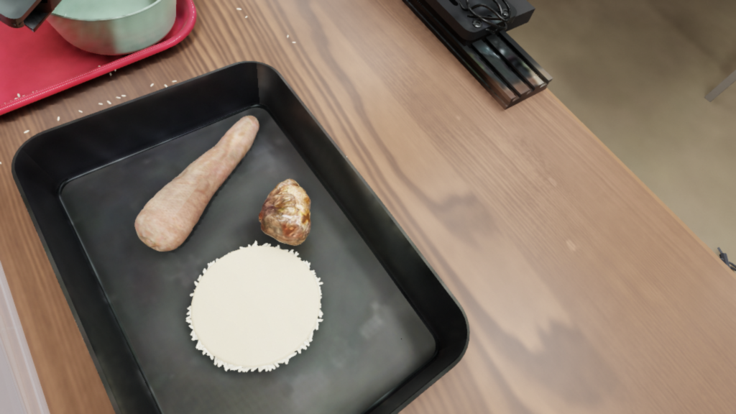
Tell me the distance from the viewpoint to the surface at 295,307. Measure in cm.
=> Somewhere near 29.8cm.
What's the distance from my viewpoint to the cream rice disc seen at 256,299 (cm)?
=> Around 29.8cm.
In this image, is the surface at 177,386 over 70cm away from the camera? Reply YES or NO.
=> NO.
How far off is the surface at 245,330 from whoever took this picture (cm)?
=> 28.6cm or so.
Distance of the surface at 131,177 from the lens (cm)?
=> The depth is 33.7cm.
